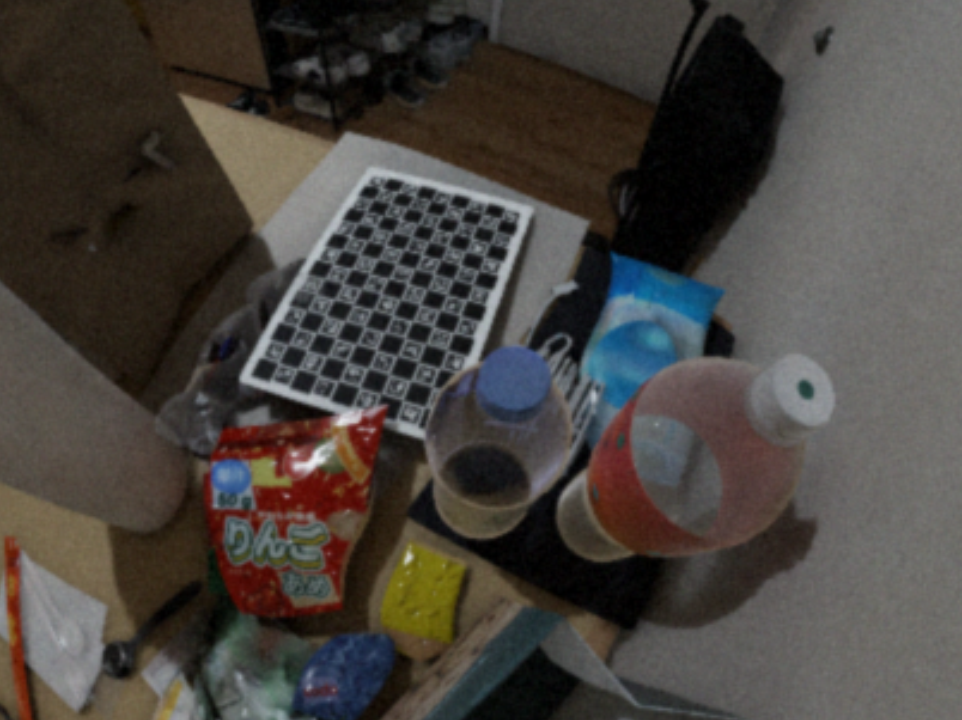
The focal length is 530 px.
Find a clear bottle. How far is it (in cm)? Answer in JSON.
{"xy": [520, 412], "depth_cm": 21.4}
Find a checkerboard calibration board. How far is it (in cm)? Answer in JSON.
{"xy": [417, 293], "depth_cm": 49.3}
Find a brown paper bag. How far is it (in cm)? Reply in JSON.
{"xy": [49, 144], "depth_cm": 25.5}
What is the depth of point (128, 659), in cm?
34.9
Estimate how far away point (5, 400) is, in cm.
19.2
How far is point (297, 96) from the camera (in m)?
1.541
